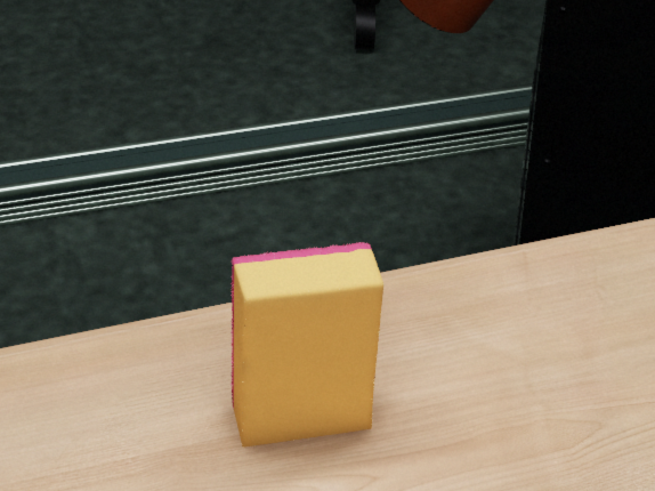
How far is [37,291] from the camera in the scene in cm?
184.7

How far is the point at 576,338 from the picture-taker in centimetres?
95.2

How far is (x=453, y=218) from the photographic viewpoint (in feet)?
6.41

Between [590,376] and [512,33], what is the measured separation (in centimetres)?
132.2

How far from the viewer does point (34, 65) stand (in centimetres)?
212.5

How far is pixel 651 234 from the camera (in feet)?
3.33

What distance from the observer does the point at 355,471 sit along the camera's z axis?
87.8 centimetres

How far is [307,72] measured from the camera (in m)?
2.13

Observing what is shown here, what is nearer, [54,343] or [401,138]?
[54,343]

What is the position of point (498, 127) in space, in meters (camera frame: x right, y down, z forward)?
(0.201, -0.139, 2.019)

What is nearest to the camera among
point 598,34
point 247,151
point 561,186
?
point 561,186

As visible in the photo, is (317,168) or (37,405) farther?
(317,168)

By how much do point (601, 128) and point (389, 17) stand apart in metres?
0.78

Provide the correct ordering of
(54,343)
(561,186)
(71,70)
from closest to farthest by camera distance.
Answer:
1. (54,343)
2. (561,186)
3. (71,70)

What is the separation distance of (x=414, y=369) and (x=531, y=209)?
0.50 m

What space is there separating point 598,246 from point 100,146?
1.03 m

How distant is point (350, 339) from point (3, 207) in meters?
1.12

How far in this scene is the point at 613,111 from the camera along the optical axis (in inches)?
58.98

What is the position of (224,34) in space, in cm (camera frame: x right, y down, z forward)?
(-13.1, -26.8, 218.3)

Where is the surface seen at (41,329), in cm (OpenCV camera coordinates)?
(-30.1, 8.8, 180.8)

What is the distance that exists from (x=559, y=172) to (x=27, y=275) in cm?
67.9

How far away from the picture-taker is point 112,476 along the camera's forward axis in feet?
2.85

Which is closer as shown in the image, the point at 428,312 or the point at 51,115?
the point at 428,312
